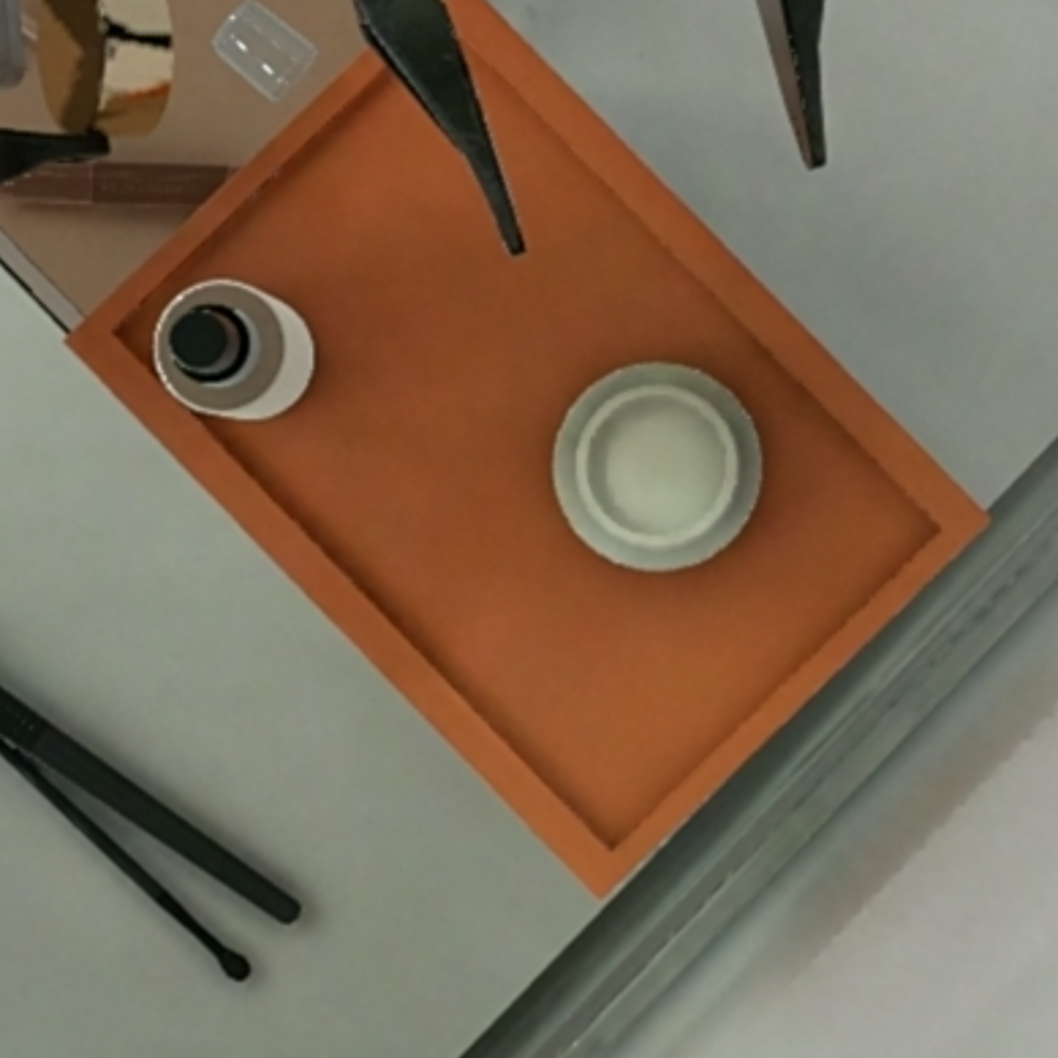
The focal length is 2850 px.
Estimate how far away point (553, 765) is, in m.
0.851
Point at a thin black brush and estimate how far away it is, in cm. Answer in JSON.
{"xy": [131, 868], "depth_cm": 106.2}
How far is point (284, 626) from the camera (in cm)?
107.2
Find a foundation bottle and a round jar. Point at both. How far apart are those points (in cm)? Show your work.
Foundation bottle: pixel (218, 354), depth ≈ 75.9 cm
Round jar: pixel (686, 469), depth ≈ 81.7 cm
Difference in the image plane ≈ 13.0 cm
Depth difference = 81.7 − 75.9 = 5.8 cm
Straight-line distance = √(difference in the image plane² + depth difference²) = √(13.0² + 5.8²) = 14.2 cm
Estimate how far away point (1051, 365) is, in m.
1.074
